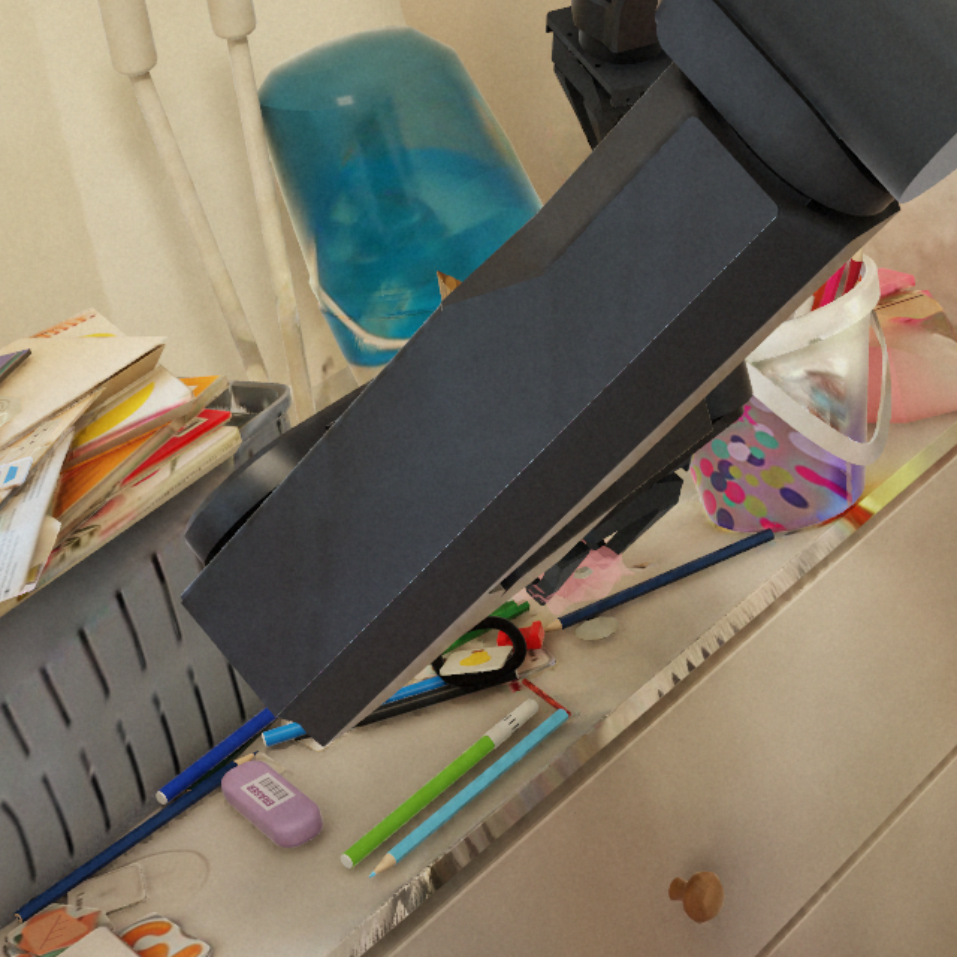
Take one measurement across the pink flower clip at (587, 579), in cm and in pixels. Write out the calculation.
Real size: about 5.3 cm
Edge pixels: (547, 606), (622, 557)
Size in pixels = sqrt((622 - 547)^2 + (606 - 557)^2) = 90 px
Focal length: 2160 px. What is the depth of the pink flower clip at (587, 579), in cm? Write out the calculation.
Depth = focal length * real size / size in pixels = 2160 * 5.3 / 90 = 127.2 cm
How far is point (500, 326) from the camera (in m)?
0.764
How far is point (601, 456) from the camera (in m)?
0.776
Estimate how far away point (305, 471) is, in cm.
83.0
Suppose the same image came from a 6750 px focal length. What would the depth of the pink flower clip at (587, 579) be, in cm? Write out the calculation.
Depth = focal length * real size / size in pixels = 6750 * 5.3 / 90 = 397.5 cm
